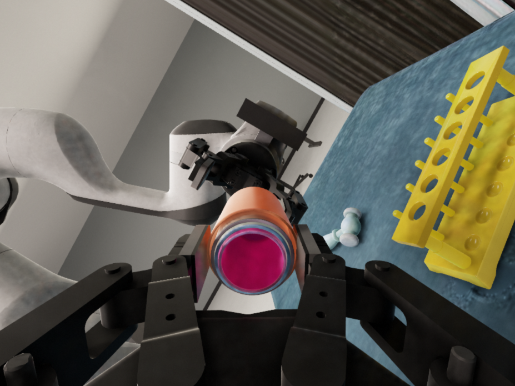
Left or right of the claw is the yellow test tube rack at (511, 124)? Right
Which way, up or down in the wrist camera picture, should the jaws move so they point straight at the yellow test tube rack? Up
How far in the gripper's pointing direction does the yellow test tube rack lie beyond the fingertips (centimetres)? 18.9 centimeters
